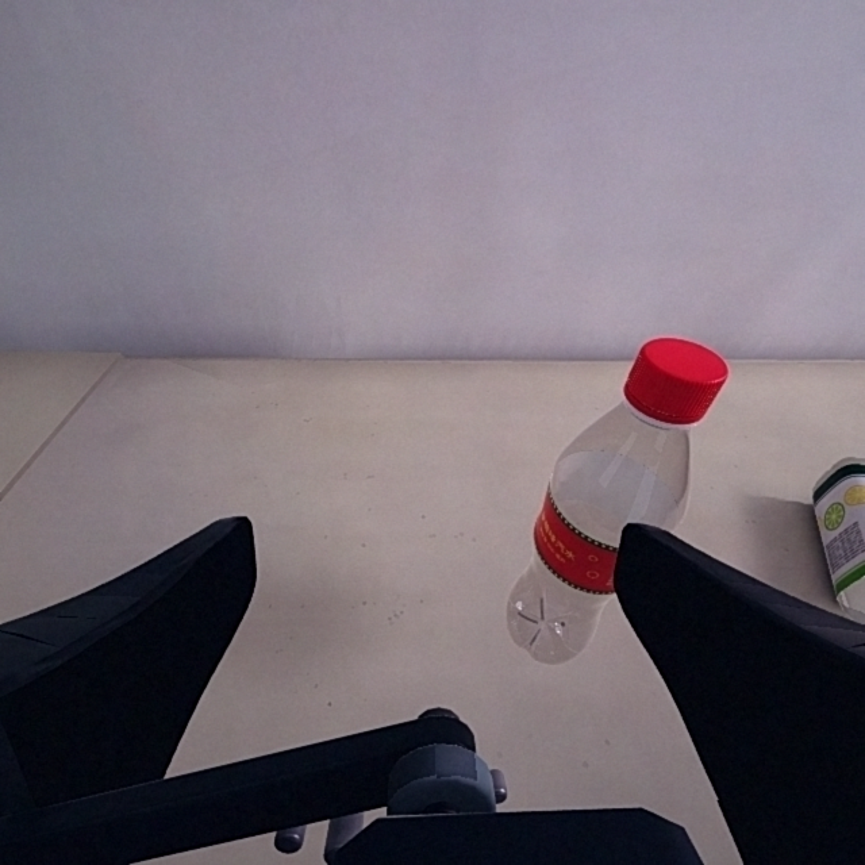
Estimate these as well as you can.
Prompt: From the wrist camera view, how far is the clear soda bottle located at (550, 614) from the fingertips (centimetres)? Roughly is fine. Number only.
Response: 17

Prompt: Which way, and how far, should the hand shift sideways to be centered on the surface at (293, 858) (centimetres)? Roughly is fine. Number only. Count right as positive.
Response: -7

Prompt: How far ahead of your fingertips is the surface at (385, 565), counting only the way the gripper faces (centimetres)? Roughly is fine. Number only.
Response: 19

Prompt: Move the end effector until it points at the surface at (385, 565) — how far in each direction, sideways and vertical (centimetres)? Roughly is fine. Number only. Positive means right and down.
Response: [-3, 15]

Prompt: Report the depth value at the surface at (258, 423). Give it in centimetres. Roughly is fine. Number only.
Response: 46

Prompt: How far ahead of the fingertips, along the approach axis, is the surface at (293, 858) (centimetres)? Roughly is fine. Number only.
Response: 4

Prompt: What vertical correction in the tool frame aligns the tool tip with the surface at (293, 858) (centimetres)? Roughly is fine. Number only. Positive means down.
Response: 21

